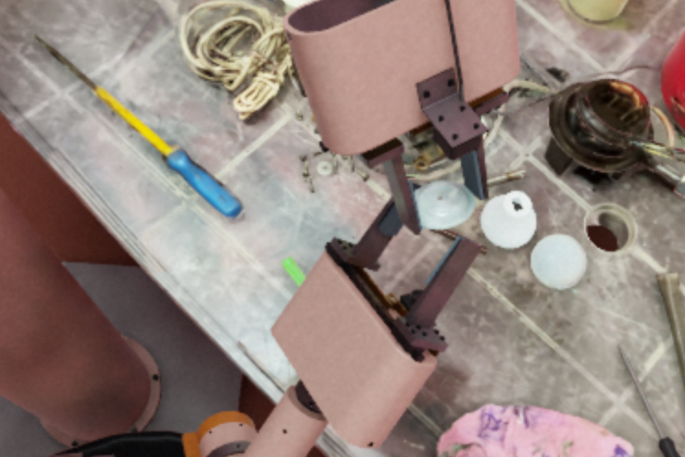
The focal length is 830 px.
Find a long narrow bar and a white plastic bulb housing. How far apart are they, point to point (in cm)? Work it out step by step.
Long narrow bar: at (684, 338), depth ≈ 84.2 cm
White plastic bulb housing: at (502, 213), depth ≈ 83.4 cm
Gap in the image plane ≈ 22.3 cm
Depth gap = 84.2 - 83.4 = 0.8 cm
Distance = sqrt(gap in the image plane^2 + depth gap^2) = sqrt(22.3^2 + 0.8^2) = 22.3 cm
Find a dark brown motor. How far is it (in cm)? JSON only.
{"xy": [595, 142], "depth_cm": 82.5}
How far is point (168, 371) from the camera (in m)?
1.495
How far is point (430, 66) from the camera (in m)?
0.511
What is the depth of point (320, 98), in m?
0.495
